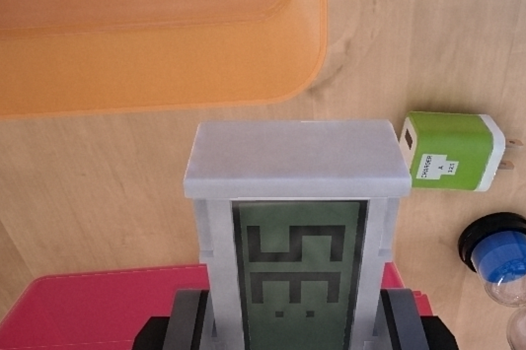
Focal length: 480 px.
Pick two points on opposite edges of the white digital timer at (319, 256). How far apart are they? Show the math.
Physical span ≈ 3.3 cm
Endpoints: (199, 256), (392, 256)
Span in pixels = 392 - 199 = 193 px
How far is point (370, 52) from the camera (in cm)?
22.7
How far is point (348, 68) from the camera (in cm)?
23.1
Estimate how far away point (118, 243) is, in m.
0.299
